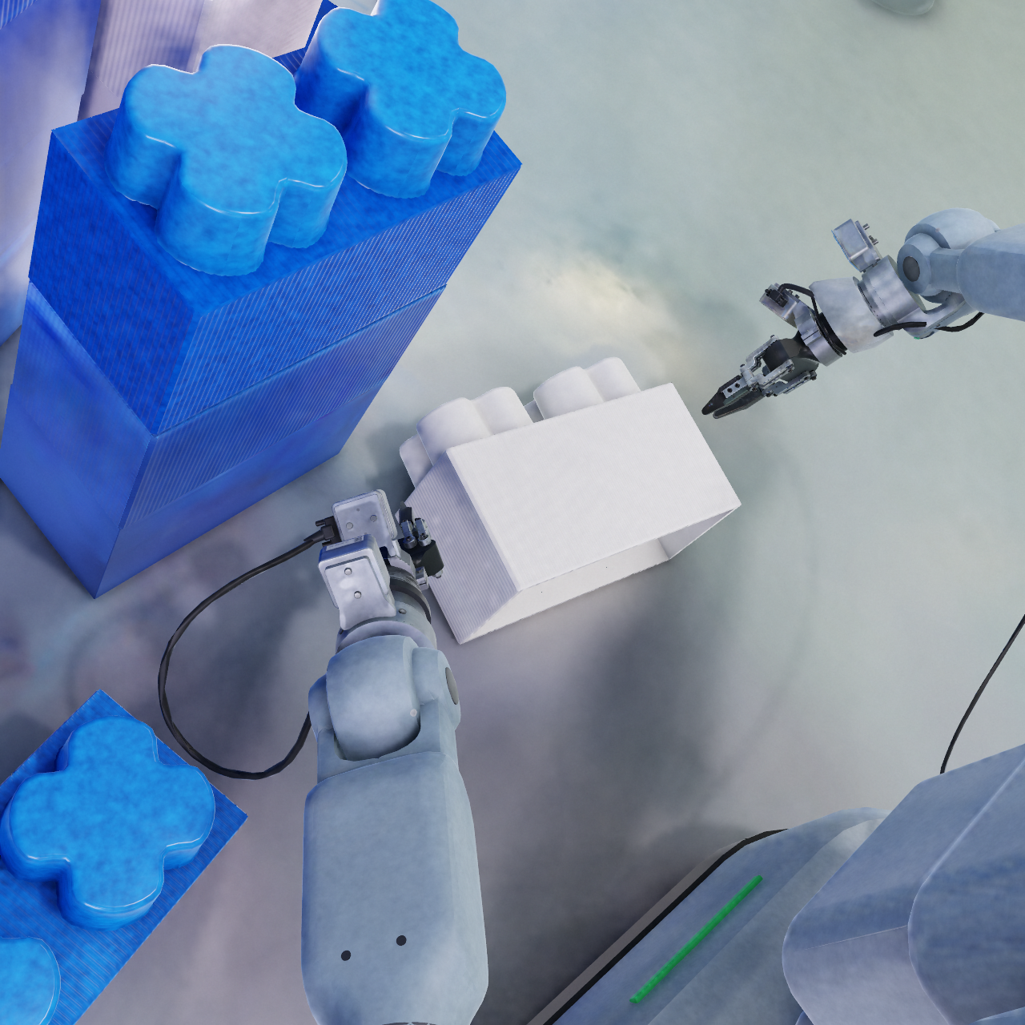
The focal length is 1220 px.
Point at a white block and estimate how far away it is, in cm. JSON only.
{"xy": [511, 553], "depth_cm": 113.2}
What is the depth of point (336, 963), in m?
0.67
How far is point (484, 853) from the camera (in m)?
1.15
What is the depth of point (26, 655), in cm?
105.7
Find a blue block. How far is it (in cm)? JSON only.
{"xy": [353, 162], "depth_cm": 81.8}
